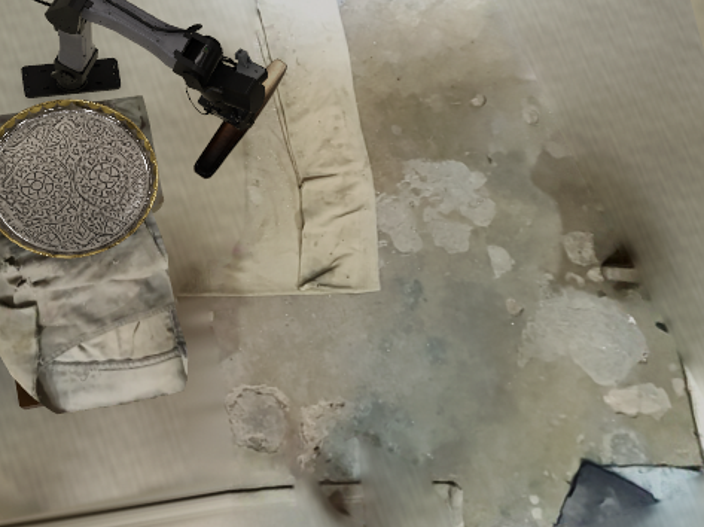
The camera depth at the surface at (23, 317) is 1.85 m.
The long tapered wooden bar at (206, 163) and the round silver plate at (101, 167) are 0.23 m apart.
From the lens, the round silver plate at (101, 167) is about 1.92 m away.
In camera coordinates, the long tapered wooden bar at (206, 163) has a depth of 2.07 m.
A straight line from the surface at (139, 238) to the surface at (109, 167) would be 0.15 m long.
